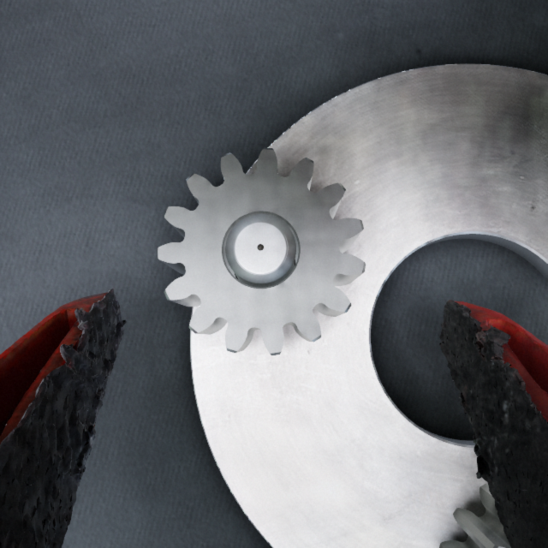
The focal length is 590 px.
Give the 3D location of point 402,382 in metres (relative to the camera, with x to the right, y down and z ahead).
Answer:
(0.032, 0.027, 0.147)

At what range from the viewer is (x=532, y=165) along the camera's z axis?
144 millimetres

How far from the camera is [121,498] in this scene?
0.475ft

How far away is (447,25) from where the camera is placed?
15.7 cm

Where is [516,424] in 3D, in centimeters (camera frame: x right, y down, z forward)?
(3.2, 2.0, 7.7)

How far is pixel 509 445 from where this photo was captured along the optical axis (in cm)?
8.0

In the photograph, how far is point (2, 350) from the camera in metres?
0.149

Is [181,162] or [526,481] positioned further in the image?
[181,162]

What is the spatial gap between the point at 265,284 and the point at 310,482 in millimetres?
51

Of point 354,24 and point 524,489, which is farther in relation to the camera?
point 354,24

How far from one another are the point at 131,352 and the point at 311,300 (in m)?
0.056

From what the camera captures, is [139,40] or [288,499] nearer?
[288,499]

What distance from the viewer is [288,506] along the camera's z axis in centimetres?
13.6

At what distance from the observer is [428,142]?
0.477ft

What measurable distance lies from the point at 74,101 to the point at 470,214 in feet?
0.351

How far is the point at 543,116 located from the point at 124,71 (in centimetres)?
10.9

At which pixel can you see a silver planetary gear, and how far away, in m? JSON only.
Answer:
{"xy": [261, 312], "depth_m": 0.116}

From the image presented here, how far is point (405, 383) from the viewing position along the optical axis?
0.482 feet
